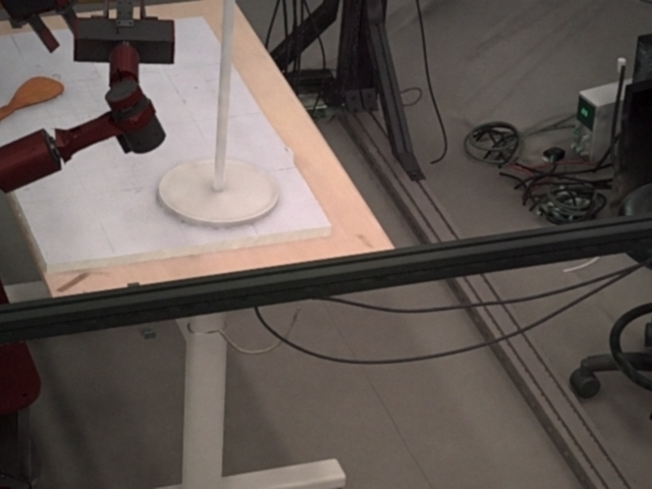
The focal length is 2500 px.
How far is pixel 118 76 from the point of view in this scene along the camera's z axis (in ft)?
12.711

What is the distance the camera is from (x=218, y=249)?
13.849ft

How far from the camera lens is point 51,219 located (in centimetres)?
424.3

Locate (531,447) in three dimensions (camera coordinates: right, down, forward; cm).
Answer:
(39.7, 39.3, 483.9)

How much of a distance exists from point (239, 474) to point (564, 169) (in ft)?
4.436

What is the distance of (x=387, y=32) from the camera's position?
20.507 feet

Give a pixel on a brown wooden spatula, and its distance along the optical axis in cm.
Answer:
(51, 90), 460.0 cm

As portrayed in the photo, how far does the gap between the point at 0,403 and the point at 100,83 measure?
67.9cm

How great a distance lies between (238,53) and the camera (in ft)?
15.791

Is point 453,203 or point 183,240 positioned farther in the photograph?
point 453,203

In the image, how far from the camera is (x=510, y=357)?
502.2 centimetres

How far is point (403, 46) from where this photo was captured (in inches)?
243.75

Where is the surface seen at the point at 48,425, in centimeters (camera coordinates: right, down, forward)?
(-53.5, 34.9, 483.0)

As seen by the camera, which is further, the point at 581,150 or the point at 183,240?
the point at 581,150

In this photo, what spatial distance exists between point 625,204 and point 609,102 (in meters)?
0.953

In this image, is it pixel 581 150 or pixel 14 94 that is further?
pixel 581 150

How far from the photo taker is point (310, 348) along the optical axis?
5084 mm

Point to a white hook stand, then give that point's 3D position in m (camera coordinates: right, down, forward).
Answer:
(229, 194), at (-0.166, -0.087, 4.318)

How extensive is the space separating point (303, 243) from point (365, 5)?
1546mm
